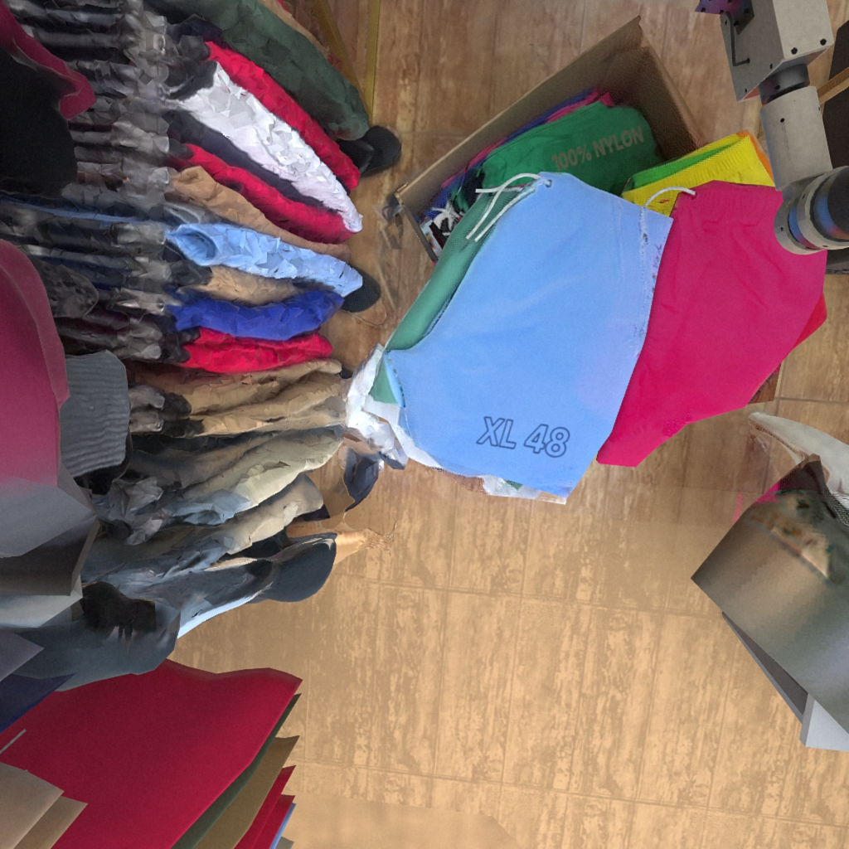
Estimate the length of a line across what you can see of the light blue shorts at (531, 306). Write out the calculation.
True span: about 43.7 cm
Opposite edges: (472, 469), (578, 179)
Span in pixels = sqrt((578 - 472)^2 + (469 - 179)^2) = 309 px
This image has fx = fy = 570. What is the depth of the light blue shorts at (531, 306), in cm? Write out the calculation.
Distance from the camera = focal length * true span / span in pixels = 570 * 43.7 / 309 = 80.6 cm
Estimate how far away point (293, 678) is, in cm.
114.6
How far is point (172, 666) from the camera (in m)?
1.152
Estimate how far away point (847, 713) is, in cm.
96.3
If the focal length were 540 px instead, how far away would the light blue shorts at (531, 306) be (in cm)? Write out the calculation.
Distance from the camera = focal length * true span / span in pixels = 540 * 43.7 / 309 = 76.4 cm
